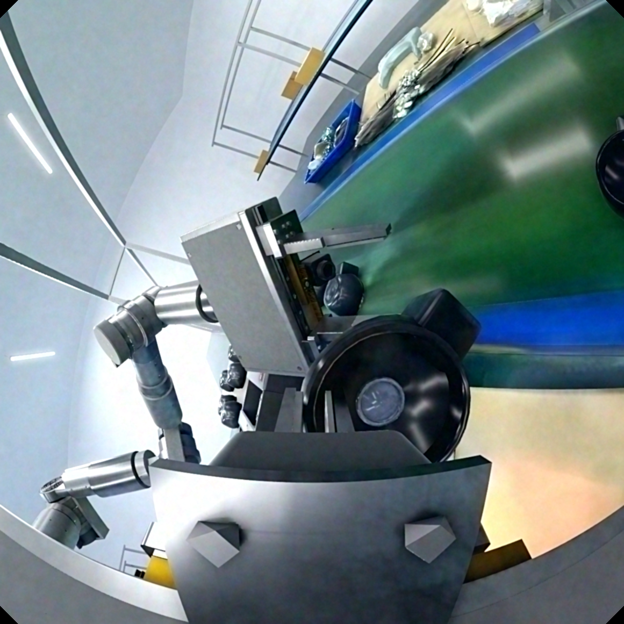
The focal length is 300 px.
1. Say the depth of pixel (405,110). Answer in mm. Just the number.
493
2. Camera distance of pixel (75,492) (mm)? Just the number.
401
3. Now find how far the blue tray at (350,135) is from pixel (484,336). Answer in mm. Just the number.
729
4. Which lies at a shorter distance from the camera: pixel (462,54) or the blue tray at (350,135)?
pixel (462,54)
